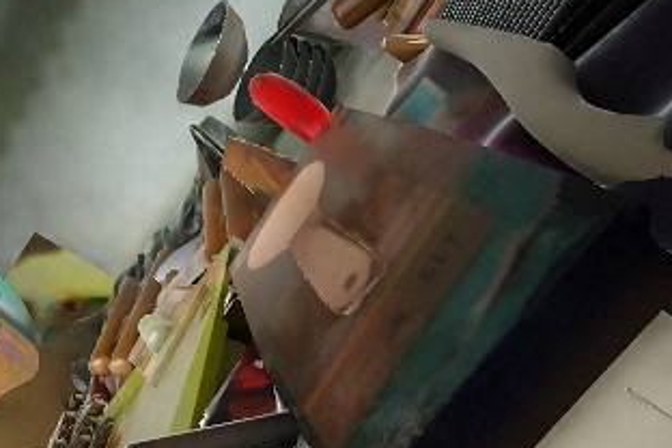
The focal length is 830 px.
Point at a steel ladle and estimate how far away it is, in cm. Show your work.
Location: (227, 59)
Endpoints: (194, 105), (239, 15)
Span in the image = √((239 − 194)² + (105 − 15)²) = 101 px
True span ≈ 8.0 cm
Distance = focal length × true span ÷ span in the image = 830 × 8.0 ÷ 101 = 65.7 cm
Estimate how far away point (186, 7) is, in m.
0.875
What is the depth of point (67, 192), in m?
1.021
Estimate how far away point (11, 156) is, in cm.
99.9
